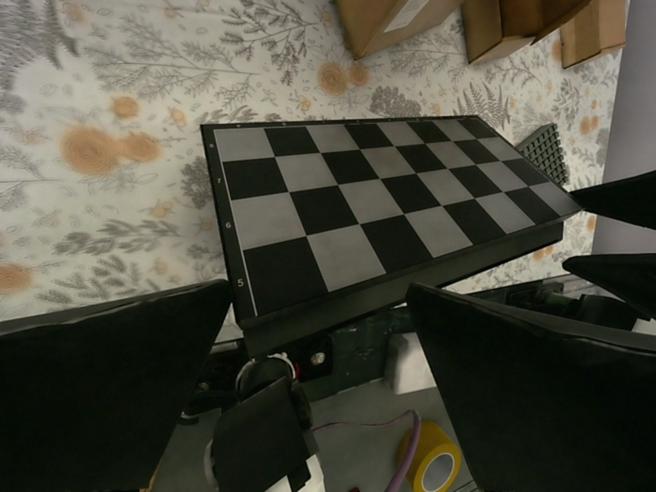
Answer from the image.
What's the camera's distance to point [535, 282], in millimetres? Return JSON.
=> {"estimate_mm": 510}
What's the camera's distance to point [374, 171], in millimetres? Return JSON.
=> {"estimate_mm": 171}
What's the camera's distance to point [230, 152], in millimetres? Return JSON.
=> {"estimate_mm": 153}
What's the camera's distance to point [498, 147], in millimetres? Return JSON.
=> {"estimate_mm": 230}
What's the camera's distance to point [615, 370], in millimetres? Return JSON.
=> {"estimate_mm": 31}
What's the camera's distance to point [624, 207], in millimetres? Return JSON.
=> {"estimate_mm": 195}
